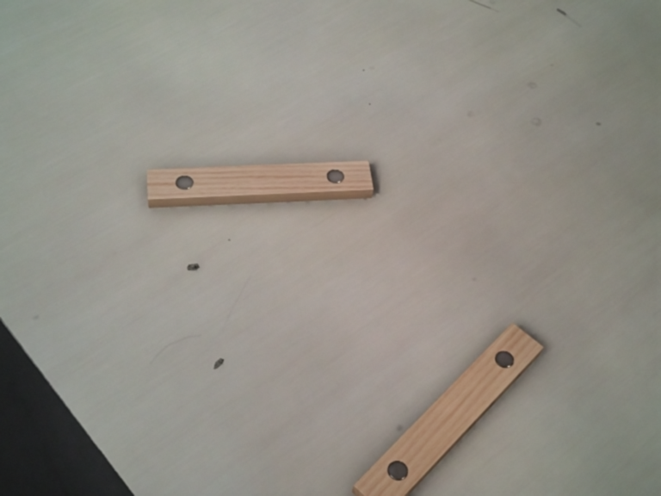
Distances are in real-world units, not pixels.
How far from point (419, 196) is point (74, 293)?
168mm

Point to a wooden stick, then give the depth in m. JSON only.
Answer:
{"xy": [245, 188], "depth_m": 0.509}

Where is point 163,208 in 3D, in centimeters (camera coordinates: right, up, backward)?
(-7.8, 1.8, -50.7)

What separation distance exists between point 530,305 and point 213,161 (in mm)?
166

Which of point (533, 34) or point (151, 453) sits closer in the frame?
point (151, 453)

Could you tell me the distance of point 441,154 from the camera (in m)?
0.540

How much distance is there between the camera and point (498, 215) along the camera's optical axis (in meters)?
0.521

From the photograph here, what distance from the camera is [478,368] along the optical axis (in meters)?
0.466

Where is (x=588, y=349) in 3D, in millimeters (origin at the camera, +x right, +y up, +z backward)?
(115, -45, -484)

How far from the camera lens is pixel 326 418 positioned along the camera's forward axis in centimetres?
45.4

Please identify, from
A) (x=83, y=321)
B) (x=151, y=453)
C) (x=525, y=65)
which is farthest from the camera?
(x=525, y=65)

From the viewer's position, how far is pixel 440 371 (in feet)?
1.547

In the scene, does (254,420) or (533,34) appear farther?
(533,34)

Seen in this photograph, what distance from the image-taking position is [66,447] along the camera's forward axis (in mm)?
24

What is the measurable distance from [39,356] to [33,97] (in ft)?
0.478

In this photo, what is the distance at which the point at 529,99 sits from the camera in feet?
1.855

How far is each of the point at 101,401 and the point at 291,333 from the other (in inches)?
3.38

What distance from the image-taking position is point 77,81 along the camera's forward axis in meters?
0.547
